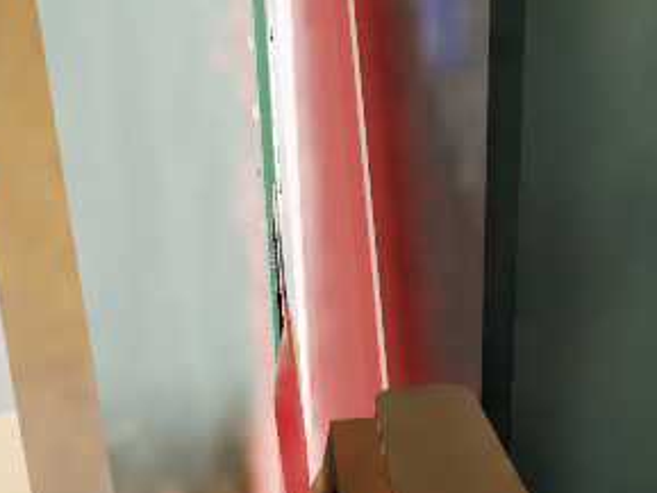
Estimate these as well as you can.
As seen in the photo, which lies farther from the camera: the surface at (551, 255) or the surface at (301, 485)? The surface at (301, 485)
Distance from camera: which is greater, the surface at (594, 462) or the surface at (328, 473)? The surface at (594, 462)
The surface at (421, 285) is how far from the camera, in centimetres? Approx. 11.2 centimetres
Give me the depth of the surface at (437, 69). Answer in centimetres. Approx. 9.4 centimetres
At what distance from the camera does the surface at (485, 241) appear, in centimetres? Approx. 7.9 centimetres
